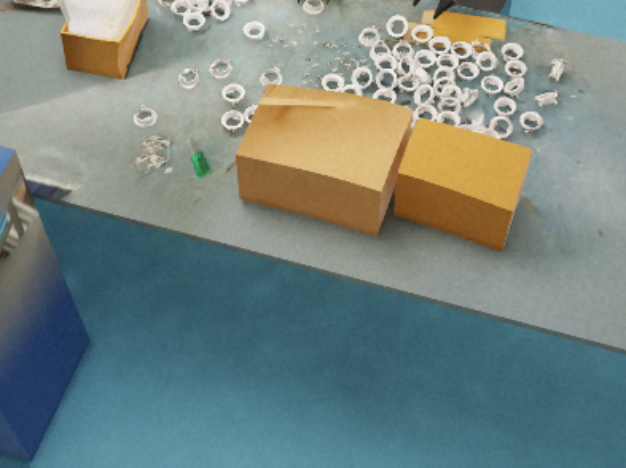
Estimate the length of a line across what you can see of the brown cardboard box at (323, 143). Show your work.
Actual size ≈ 32.6 cm
Endpoints: (303, 214), (338, 91)
Size in the image = √((338 - 303)² + (214 - 91)²) = 128 px
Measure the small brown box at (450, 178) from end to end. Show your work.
Actual size ≈ 29.9 cm
Endpoints: (401, 162), (519, 201)
Size in the image = √((519 - 401)² + (201 - 162)²) = 124 px
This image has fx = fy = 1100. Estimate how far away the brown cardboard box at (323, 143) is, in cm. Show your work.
Distance = focal length × actual size / size in the image = 1100 × 32.6 / 128 = 280.2 cm
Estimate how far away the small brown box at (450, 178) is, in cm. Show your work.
Distance = focal length × actual size / size in the image = 1100 × 29.9 / 124 = 265.2 cm
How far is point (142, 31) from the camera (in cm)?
316.2
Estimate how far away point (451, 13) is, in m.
3.237
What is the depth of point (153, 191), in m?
2.834
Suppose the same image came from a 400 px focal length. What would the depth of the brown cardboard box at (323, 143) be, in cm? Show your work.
Distance = focal length × actual size / size in the image = 400 × 32.6 / 128 = 101.9 cm
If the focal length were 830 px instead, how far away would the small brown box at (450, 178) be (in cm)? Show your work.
Distance = focal length × actual size / size in the image = 830 × 29.9 / 124 = 200.1 cm
